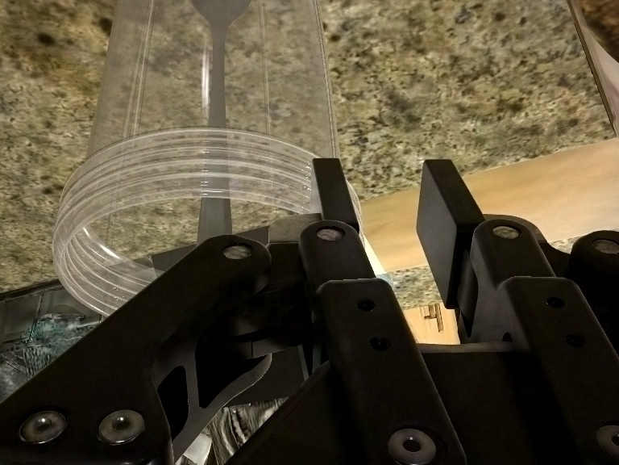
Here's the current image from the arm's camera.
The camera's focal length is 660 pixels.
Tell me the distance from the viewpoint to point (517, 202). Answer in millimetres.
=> 695
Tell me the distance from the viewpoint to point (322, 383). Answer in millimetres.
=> 96
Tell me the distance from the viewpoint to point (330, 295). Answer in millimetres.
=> 103
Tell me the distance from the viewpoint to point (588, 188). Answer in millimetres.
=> 679
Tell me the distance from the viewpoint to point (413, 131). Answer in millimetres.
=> 452
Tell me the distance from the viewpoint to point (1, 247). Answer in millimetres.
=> 555
